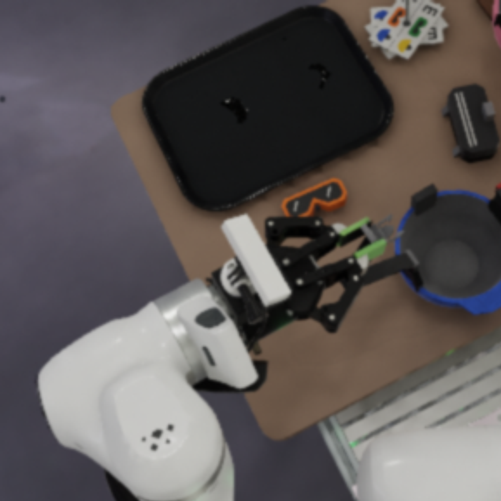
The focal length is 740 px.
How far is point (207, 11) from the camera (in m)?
2.292
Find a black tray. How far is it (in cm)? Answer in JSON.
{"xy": [260, 143], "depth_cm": 111.8}
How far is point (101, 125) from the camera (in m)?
2.187
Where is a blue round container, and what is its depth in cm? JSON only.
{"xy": [449, 245], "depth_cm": 103.8}
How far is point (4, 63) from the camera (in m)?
2.288
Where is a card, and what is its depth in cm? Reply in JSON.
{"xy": [383, 37], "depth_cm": 114.4}
